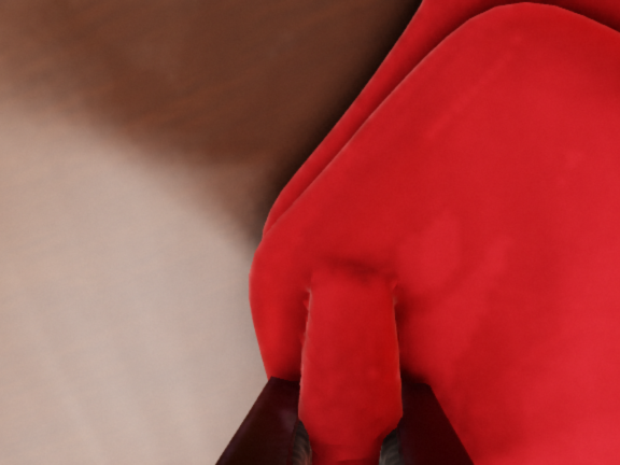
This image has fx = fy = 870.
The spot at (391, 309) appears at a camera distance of 0.082 m.
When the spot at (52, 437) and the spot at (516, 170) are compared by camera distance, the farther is the spot at (52, 437).
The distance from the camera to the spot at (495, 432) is 0.093 m.
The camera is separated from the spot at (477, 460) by 0.096 m.
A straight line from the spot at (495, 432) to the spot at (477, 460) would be 0.005 m long.
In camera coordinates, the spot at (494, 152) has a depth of 0.075 m.
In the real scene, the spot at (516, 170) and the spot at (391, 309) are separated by 0.017 m, point to point.
